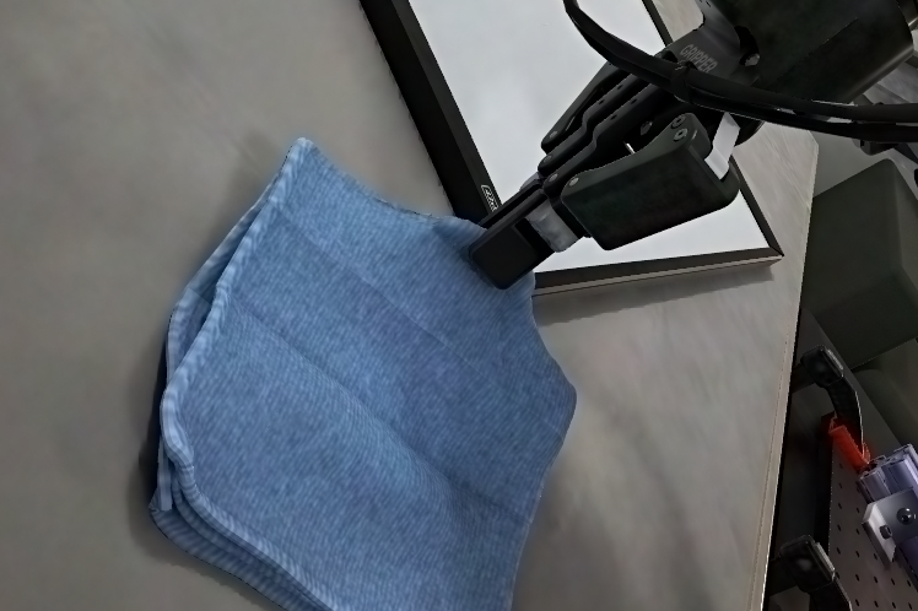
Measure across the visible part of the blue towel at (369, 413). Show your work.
Actual size ≈ 14.8 cm
Edge pixels: (274, 603), (468, 219)
Size in pixels = √((468 - 274)² + (603 - 219)²) = 430 px
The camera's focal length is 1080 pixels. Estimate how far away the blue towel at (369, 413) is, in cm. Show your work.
Depth = focal length · actual size / size in pixels = 1080 · 14.8 / 430 = 37.2 cm
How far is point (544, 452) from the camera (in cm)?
41.9
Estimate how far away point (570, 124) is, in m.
0.431
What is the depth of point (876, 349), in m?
2.252
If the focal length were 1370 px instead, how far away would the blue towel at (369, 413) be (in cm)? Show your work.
Depth = focal length · actual size / size in pixels = 1370 · 14.8 / 430 = 47.2 cm
